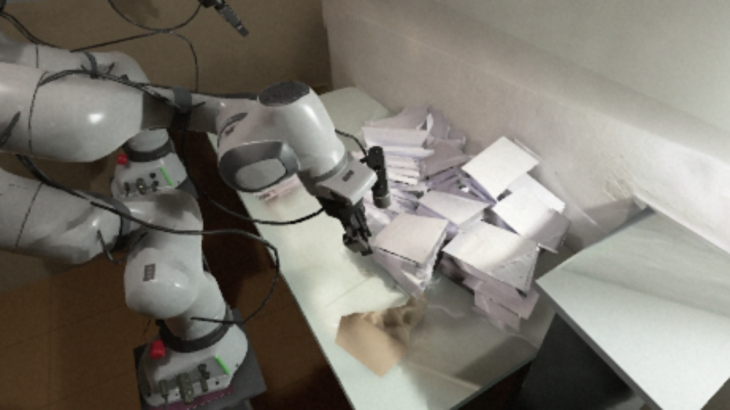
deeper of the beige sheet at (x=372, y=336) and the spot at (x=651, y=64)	The beige sheet at (x=372, y=336).
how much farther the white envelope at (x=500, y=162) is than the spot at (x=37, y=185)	51.1 centimetres.
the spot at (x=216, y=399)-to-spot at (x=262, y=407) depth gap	73.2 centimetres.
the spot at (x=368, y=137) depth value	136.5 centimetres.
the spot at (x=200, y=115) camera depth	70.1 centimetres.
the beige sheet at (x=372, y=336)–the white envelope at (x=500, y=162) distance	55.6 centimetres.
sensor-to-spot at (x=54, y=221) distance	65.1 centimetres.
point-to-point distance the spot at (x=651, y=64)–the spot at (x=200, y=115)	83.7 centimetres.
